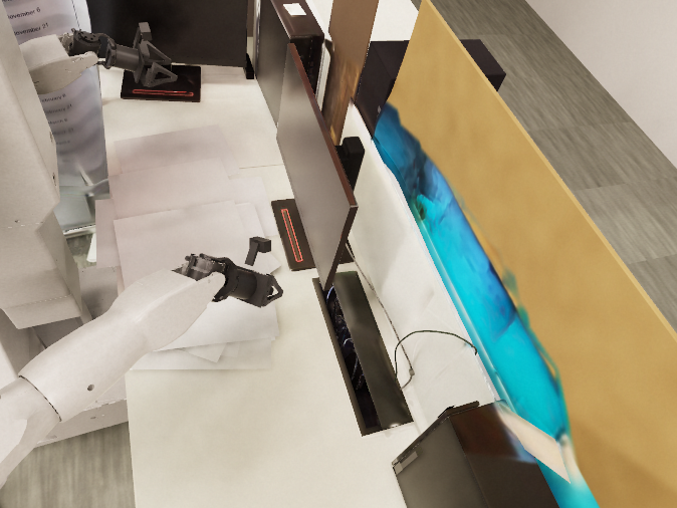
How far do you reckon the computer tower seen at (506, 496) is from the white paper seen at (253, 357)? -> 59.3 cm
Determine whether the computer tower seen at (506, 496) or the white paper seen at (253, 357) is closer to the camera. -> The computer tower
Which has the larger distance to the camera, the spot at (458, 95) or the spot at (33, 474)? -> The spot at (33, 474)
